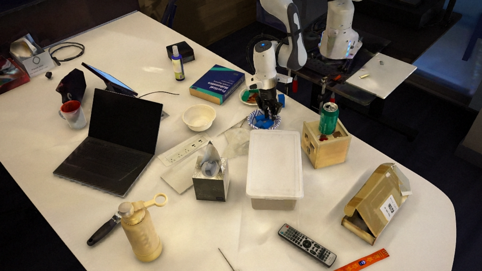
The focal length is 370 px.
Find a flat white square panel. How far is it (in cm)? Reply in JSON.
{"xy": [391, 75], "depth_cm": 166.3}
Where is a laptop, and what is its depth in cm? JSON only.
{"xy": [119, 138], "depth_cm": 161.5}
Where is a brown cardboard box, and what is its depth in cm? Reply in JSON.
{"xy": [378, 199], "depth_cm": 126.3}
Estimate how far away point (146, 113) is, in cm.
156.4
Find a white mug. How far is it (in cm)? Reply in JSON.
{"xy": [76, 119], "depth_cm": 168.0}
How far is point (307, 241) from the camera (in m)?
1.241
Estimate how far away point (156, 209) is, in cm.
138.5
